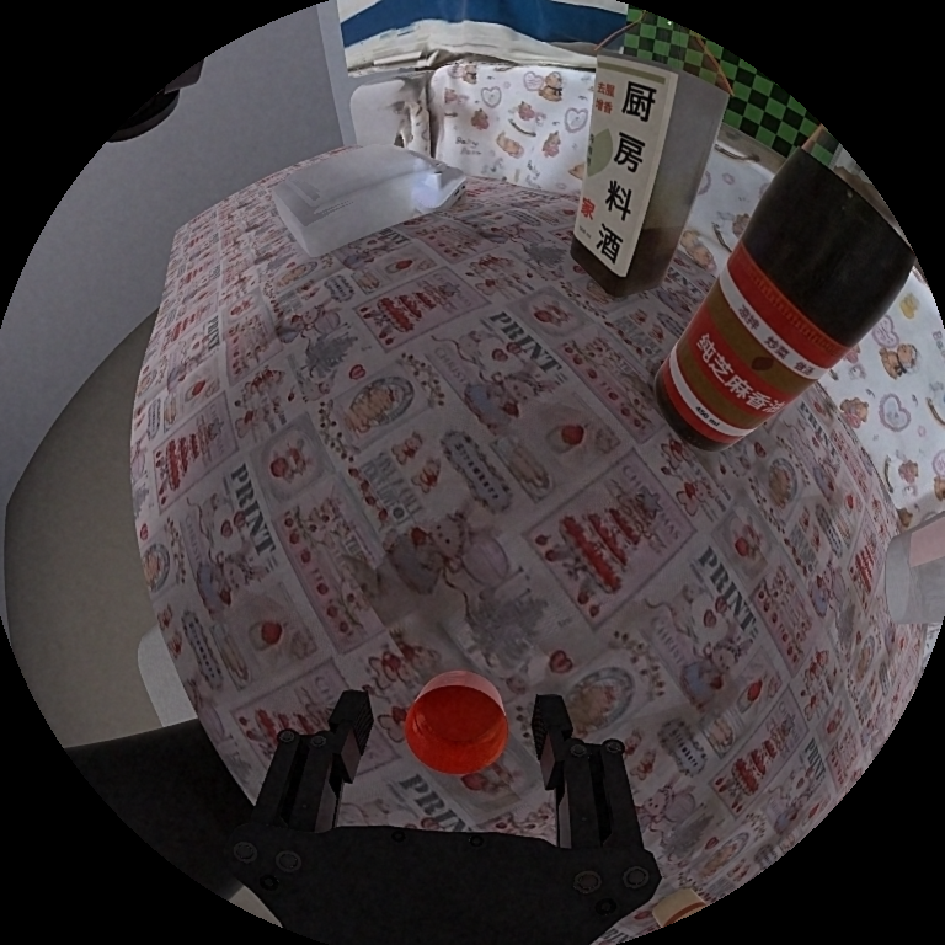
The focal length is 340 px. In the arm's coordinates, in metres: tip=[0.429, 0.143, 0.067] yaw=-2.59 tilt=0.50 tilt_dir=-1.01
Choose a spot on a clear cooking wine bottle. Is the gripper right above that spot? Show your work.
Clear cooking wine bottle: at (647, 164)
Spot straight below the gripper: (455, 691)
Gap right in the picture ≈ 0.099 m
Gap up in the picture ≈ 0.229 m
Picture right, in the arm's axes = (cos(yaw), sin(yaw)) = (cos(-2.59), sin(-2.59)) = (-0.852, -0.524)
Picture up, in the arm's axes = (-sin(yaw), cos(yaw)) = (0.524, -0.852)
Move = gap right × picture right + gap up × picture up = 0.099 × (-0.852, -0.524) + 0.229 × (0.524, -0.852) = (0.036, -0.247) m
Goal = tip + move = (0.429, 0.143) + (0.036, -0.247) = (0.465, -0.104) m
Distance to move = √(0.036² + (-0.247)²) = 0.250 m
Lined up (within 0.02 m)? 0.250 ≥ 0.02, so no
